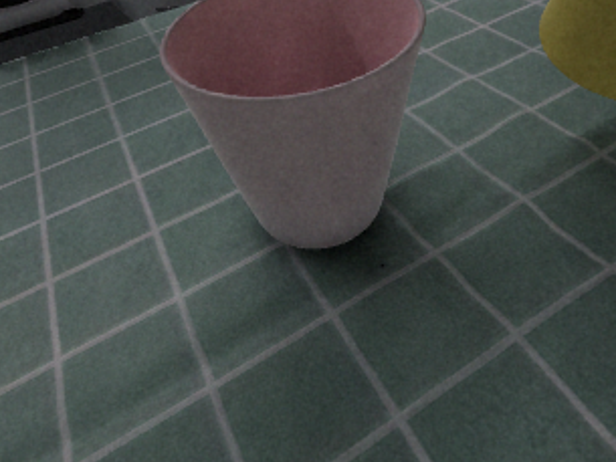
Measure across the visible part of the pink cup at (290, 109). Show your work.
True size ≈ 6.7 cm
Edges: (217, 155), (423, 29)
Apparent size = √((423 - 217)² + (155 - 29)²) = 241 px
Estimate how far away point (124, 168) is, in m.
0.206
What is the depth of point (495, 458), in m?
0.109
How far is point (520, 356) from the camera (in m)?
0.123
